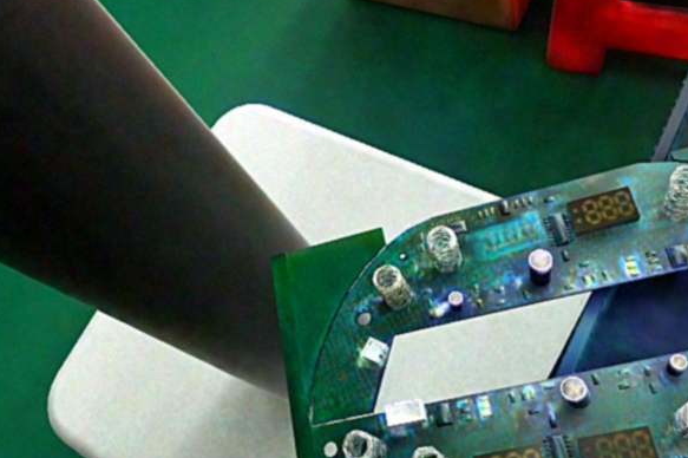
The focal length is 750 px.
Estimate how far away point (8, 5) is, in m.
0.258
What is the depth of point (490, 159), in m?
1.093
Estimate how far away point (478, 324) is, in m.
0.757
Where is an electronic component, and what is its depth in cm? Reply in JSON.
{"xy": [622, 209], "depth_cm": 22.6}
